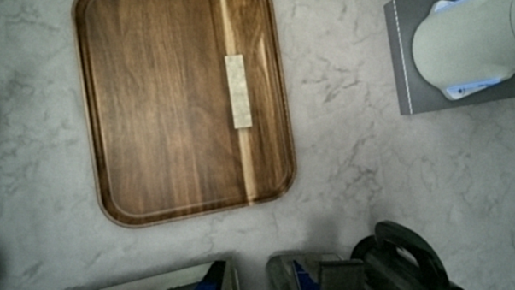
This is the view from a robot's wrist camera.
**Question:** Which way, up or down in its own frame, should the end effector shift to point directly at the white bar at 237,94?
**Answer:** up

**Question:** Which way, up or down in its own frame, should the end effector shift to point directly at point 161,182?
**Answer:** down

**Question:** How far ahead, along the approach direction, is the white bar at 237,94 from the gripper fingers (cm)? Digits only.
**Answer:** 26.2

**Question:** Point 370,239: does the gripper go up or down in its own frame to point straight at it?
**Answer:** down

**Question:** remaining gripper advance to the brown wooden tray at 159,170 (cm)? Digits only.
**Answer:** 24.7

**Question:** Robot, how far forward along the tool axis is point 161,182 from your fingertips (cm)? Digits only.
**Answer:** 24.7

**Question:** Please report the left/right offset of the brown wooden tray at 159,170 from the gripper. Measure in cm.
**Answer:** left 15.7

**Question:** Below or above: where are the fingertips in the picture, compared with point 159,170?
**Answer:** Below.

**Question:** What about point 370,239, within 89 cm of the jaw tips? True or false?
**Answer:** True.

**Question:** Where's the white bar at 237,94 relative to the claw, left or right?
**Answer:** left

